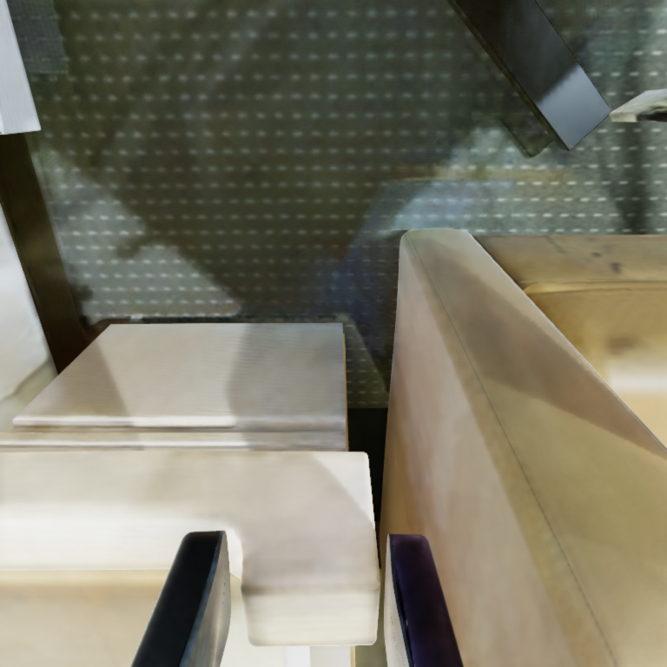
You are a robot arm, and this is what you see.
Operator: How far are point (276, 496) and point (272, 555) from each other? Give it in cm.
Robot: 1.5 cm.
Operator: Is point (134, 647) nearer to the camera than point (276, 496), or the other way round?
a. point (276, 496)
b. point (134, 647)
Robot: a. point (276, 496)
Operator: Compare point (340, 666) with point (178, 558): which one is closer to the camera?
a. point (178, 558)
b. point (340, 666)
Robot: a. point (178, 558)
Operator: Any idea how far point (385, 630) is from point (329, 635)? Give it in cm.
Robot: 1.3 cm.
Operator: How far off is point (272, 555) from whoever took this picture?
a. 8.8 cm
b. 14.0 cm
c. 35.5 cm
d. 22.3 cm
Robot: a. 8.8 cm
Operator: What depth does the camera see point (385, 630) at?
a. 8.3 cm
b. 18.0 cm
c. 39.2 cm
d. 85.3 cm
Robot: a. 8.3 cm
